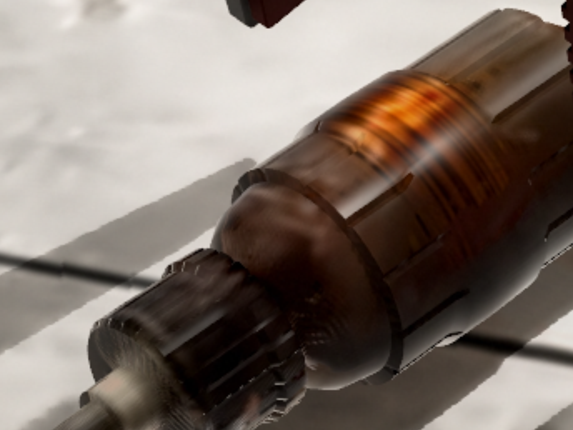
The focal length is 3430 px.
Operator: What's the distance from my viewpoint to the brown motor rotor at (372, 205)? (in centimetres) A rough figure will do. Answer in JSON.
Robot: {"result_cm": 45}
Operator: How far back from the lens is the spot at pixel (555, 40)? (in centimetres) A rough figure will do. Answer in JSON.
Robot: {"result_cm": 47}
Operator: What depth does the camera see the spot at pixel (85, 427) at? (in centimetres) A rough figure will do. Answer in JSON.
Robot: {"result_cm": 44}
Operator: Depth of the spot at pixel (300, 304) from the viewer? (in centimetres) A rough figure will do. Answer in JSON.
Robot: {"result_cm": 45}
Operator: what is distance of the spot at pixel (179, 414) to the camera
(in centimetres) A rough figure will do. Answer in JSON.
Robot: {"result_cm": 44}
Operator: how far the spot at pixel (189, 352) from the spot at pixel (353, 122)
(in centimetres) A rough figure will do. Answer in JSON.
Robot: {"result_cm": 4}
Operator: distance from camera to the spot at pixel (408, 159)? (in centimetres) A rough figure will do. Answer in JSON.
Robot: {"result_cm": 45}
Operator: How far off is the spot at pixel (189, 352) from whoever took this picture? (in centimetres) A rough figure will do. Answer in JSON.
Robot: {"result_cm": 44}
